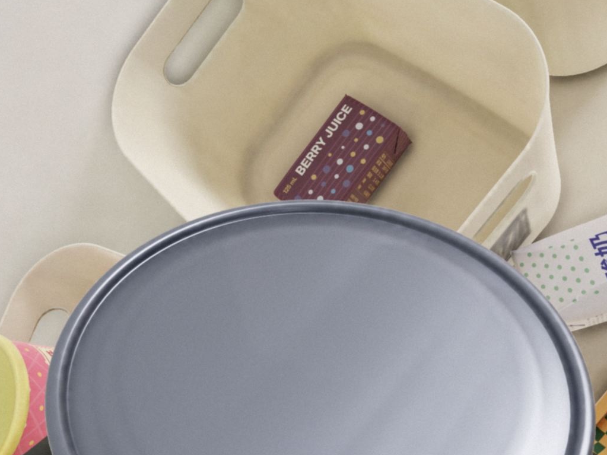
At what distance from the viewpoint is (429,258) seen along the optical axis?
10.2 centimetres

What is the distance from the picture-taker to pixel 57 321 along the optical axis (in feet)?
1.626

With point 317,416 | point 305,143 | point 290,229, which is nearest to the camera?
point 317,416

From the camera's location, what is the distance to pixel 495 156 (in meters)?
0.443

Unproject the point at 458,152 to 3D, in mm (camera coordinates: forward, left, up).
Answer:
(455, -104, 50)

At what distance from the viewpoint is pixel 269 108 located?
522mm

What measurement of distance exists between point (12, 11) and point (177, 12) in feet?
0.330

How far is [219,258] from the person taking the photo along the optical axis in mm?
102

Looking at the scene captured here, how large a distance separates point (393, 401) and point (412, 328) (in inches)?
0.51

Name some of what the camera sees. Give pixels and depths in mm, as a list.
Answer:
- purple juice box (359, 133): 460 mm

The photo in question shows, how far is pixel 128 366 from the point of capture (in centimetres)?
8.4

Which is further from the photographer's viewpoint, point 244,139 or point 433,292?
point 244,139

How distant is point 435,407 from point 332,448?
14 millimetres

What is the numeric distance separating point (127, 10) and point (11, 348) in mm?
222

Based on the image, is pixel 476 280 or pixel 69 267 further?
pixel 69 267

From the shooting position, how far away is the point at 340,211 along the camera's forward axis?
0.112 metres

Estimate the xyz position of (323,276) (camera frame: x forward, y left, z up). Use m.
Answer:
(0.099, -0.003, -0.007)

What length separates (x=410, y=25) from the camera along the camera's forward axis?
41.9 cm
